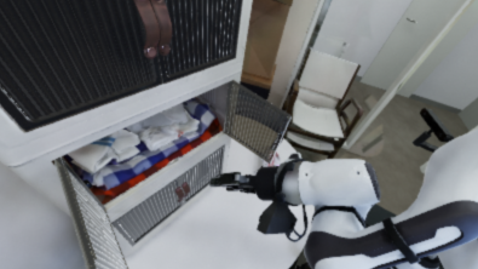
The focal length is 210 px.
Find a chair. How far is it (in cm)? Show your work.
Location: (324, 124)
Edges: (309, 136), (345, 60)
Size in the image = sqrt((345 - 309)^2 + (136 - 60)^2) = 84 px
Physical size: about 67.9 cm
Distance = focal length * physical size / size in the image = 210 * 67.9 / 84 = 169.8 cm
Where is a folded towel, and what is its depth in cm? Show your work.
Location: (173, 133)
Edges: (147, 146), (192, 117)
Size in the image = sqrt((192 - 147)^2 + (146 - 117)^2) = 54 px
Physical size: about 16.4 cm
Distance = focal length * physical size / size in the image = 210 * 16.4 / 54 = 63.8 cm
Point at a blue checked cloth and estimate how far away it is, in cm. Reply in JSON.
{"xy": [103, 182], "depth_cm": 48.9}
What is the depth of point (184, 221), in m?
0.793
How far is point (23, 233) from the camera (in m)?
0.627
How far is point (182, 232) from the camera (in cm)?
76.7
